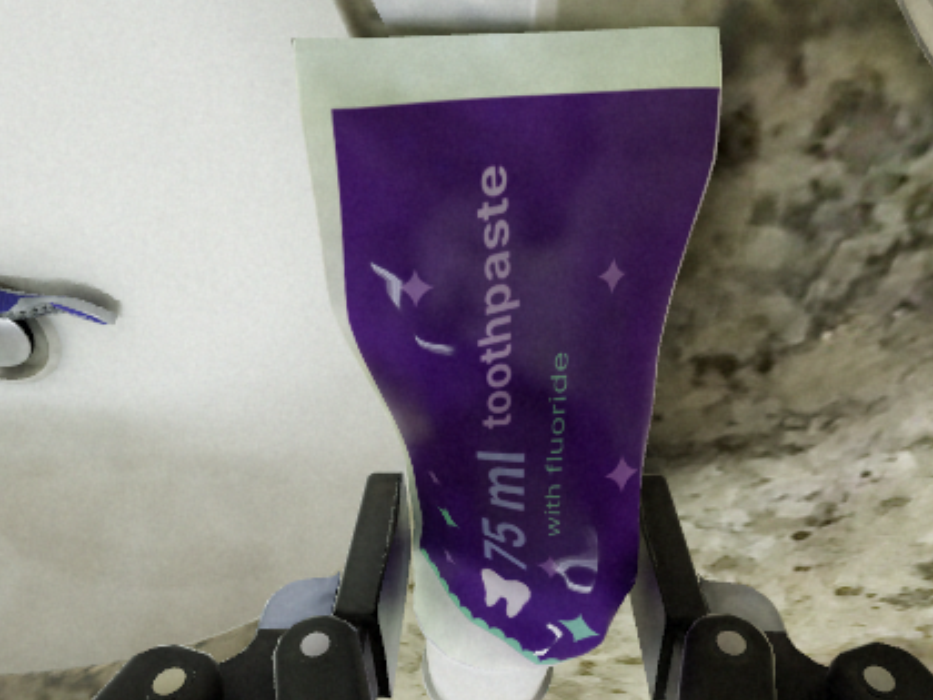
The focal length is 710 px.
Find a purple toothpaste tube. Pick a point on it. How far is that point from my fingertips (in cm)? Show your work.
Where the fingertips would meet: at (515, 500), depth ~ 14.5 cm
Purple toothpaste tube: at (487, 356), depth ~ 9.7 cm
Forward = object depth - fingertip depth = 9.7 - 14.5 = -4.8 cm
Right of the fingertips ~ -0.5 cm
Down from the fingertips ~ -2.5 cm
Total distance = sqrt(forward**2 + right**2 + down**2) = sqrt((-4.8)**2 + (-0.5)**2 + (-2.5)**2) = 5.4 cm
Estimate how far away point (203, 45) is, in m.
0.204
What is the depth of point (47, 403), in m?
0.347
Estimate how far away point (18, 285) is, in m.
0.305
